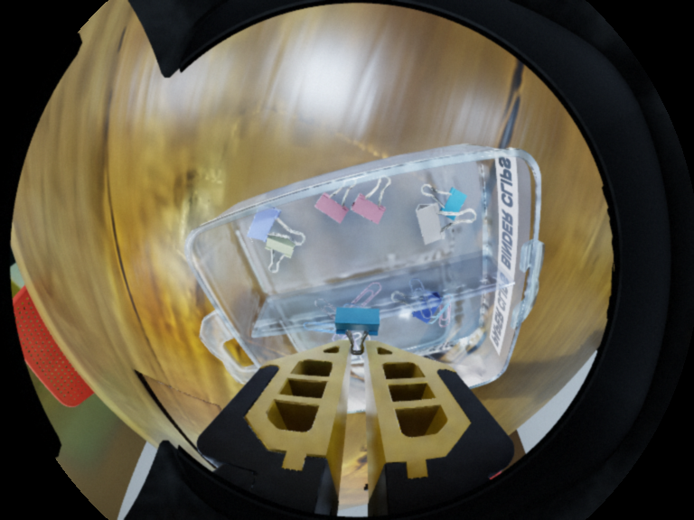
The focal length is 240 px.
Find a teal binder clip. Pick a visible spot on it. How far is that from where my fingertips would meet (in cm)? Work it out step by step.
Where the fingertips would meet: pixel (356, 349), depth ~ 9.5 cm
Teal binder clip: pixel (356, 322), depth ~ 7.9 cm
Ahead = object depth - fingertip depth = 7.9 - 9.5 = -1.6 cm
Right of the fingertips ~ -0.1 cm
Down from the fingertips ~ -1.5 cm
Distance = sqrt(ahead**2 + right**2 + down**2) = sqrt((-1.6)**2 + (-0.1)**2 + (-1.5)**2) = 2.2 cm
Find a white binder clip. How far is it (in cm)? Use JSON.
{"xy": [426, 224], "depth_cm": 11.6}
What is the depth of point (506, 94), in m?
0.090
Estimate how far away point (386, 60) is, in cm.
8.8
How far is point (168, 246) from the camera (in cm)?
13.5
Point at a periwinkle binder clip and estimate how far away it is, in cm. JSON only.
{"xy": [257, 226], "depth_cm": 11.8}
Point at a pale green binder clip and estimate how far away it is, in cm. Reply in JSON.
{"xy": [287, 252], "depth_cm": 12.8}
